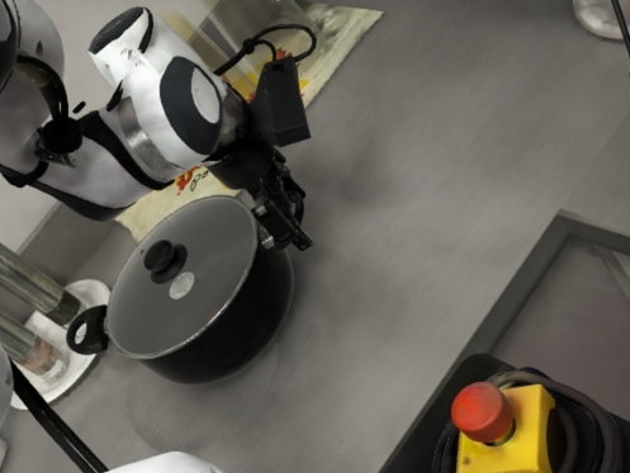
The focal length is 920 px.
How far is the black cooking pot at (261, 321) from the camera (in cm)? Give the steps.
Physical size ≈ 21.7 cm
Edge pixels: (174, 382), (287, 253)
Size in pixels = sqrt((287 - 174)^2 + (382 - 253)^2) = 171 px
Distance from the camera = focal length * physical size / size in pixels = 920 * 21.7 / 171 = 116.7 cm
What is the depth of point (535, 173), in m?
1.07
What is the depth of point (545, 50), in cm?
118.2
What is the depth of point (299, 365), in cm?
111.7
